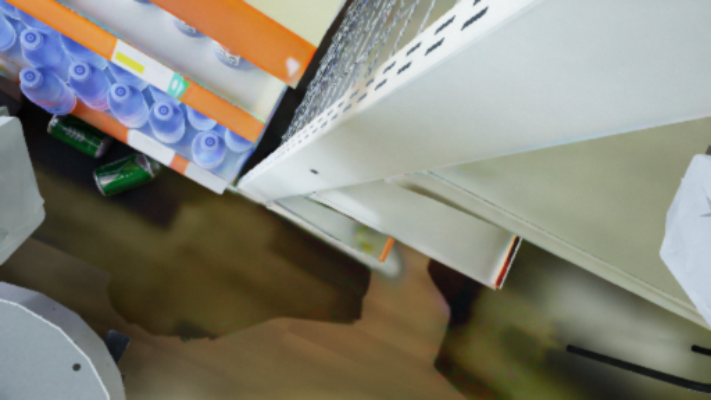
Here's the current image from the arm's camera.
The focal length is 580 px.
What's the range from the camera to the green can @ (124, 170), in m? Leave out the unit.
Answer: 1.215
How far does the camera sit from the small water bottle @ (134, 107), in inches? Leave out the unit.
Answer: 40.0
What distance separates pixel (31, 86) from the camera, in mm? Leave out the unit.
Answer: 941
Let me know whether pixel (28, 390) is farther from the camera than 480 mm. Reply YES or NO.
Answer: YES
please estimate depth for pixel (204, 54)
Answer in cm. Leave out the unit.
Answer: 74.1
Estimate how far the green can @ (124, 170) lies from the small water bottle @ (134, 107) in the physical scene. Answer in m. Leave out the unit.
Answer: 0.242
